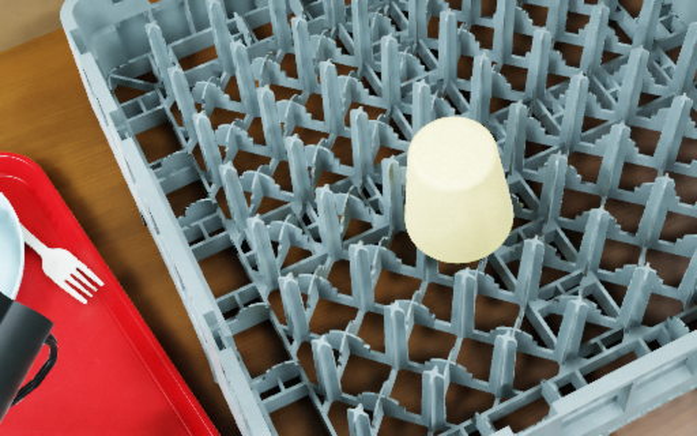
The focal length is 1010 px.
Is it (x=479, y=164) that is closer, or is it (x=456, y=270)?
(x=479, y=164)

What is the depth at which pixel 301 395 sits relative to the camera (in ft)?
2.361

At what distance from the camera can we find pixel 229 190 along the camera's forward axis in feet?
2.404

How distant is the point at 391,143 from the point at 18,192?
0.310m

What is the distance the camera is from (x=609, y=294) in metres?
0.730

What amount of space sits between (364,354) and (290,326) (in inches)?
2.22

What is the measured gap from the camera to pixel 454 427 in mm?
684

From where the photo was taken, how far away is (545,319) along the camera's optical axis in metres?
0.744

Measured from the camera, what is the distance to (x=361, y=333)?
2.457ft

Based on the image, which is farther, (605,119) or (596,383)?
(605,119)

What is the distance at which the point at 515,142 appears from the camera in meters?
0.760

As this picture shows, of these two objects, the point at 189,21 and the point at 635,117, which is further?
the point at 189,21

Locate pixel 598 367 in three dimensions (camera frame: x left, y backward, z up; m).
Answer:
(-0.177, -0.718, -0.106)

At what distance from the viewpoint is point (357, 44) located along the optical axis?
0.851 m

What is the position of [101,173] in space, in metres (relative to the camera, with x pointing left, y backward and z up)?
(0.206, -0.845, 0.037)

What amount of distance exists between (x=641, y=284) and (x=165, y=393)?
0.340 metres

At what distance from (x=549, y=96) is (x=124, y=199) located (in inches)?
14.11
